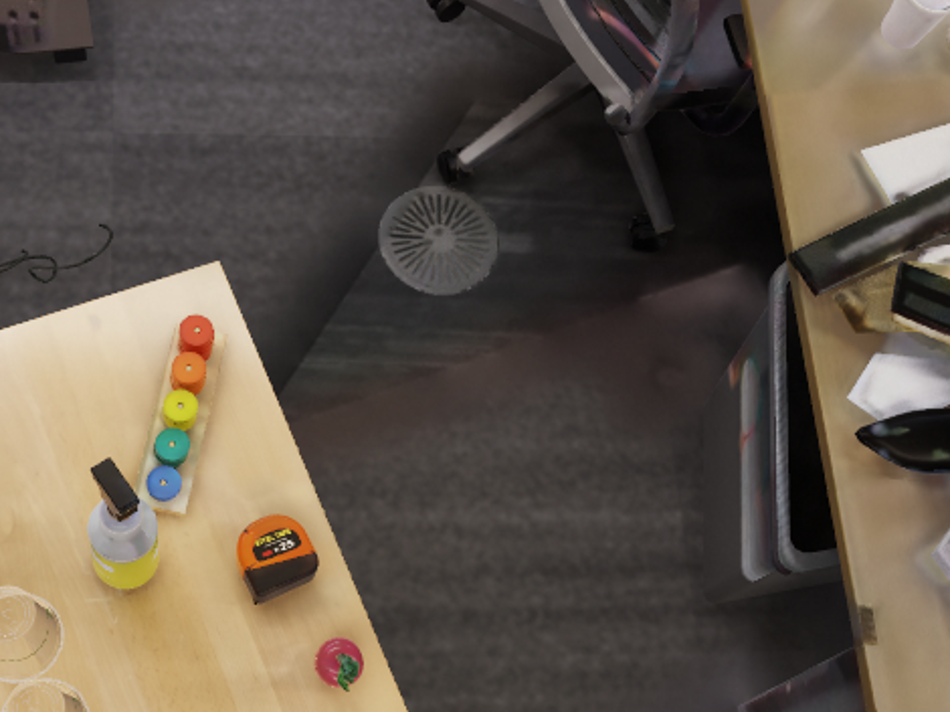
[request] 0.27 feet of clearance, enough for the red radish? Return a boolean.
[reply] True
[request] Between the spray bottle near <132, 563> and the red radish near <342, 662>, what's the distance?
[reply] 0.8 feet.
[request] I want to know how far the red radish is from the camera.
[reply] 4.8 feet.
